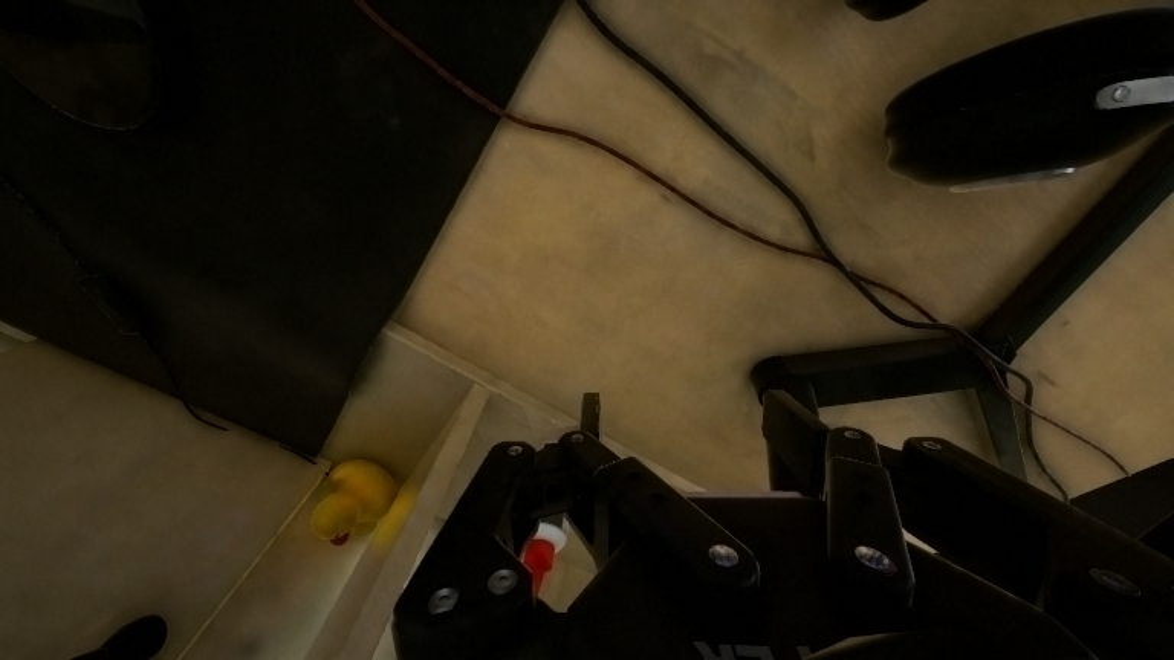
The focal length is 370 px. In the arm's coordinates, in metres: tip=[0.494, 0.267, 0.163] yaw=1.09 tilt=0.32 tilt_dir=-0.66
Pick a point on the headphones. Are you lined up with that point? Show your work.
Headphones: pixel (1049, 112)
Spot straight below the gripper: (651, 266)
Gap right in the picture: about 0.155 m
Gap up in the picture: about 0.108 m
Picture right, in the arm's axes = (cos(yaw), sin(yaw)) = (cos(1.09), sin(1.09)) = (0.462, 0.887)
Picture up, in the arm's axes = (-sin(yaw), cos(yaw)) = (-0.887, 0.462)
Move = gap right * picture right + gap up * picture up = 0.155 * (0.462, 0.887) + 0.108 * (-0.887, 0.462) = (-0.024, 0.187) m
Target = tip + move = (0.494, 0.267) + (-0.024, 0.187) = (0.470, 0.454) m
Length of the move = sqrt((-0.024)^2 + 0.187^2) = 0.189 m
Lined up (within 0.02 m)? 0.189 >= 0.02, so no
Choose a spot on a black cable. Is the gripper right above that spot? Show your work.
Black cable: pixel (650, 67)
Spot straight below the gripper: (651, 266)
Gap right in the picture: about -0.009 m
Gap up in the picture: about 0.134 m
Picture right, in the arm's axes = (cos(yaw), sin(yaw)) = (cos(1.09), sin(1.09)) = (0.462, 0.887)
Picture up, in the arm's axes = (-sin(yaw), cos(yaw)) = (-0.887, 0.462)
Move = gap right * picture right + gap up * picture up = -0.009 * (0.462, 0.887) + 0.134 * (-0.887, 0.462) = (-0.123, 0.054) m
Target = tip + move = (0.494, 0.267) + (-0.123, 0.054) = (0.371, 0.321) m
Length of the move = sqrt((-0.123)^2 + 0.054^2) = 0.134 m
Lined up (within 0.02 m)? 0.134 >= 0.02, so no
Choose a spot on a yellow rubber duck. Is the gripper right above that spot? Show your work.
Yellow rubber duck: pixel (355, 507)
Spot straight below the gripper: (651, 266)
Gap right in the picture: about -0.307 m
Gap up in the picture: about -0.251 m
Picture right, in the arm's axes = (cos(yaw), sin(yaw)) = (cos(1.09), sin(1.09)) = (0.462, 0.887)
Picture up, in the arm's axes = (-sin(yaw), cos(yaw)) = (-0.887, 0.462)
Move = gap right * picture right + gap up * picture up = -0.307 * (0.462, 0.887) + (-0.251) * (-0.887, 0.462) = (0.081, -0.388) m
Target = tip + move = (0.494, 0.267) + (0.081, -0.388) = (0.575, -0.121) m
Length of the move = sqrt(0.081^2 + (-0.388)^2) = 0.396 m
Lined up (within 0.02 m)? 0.396 >= 0.02, so no
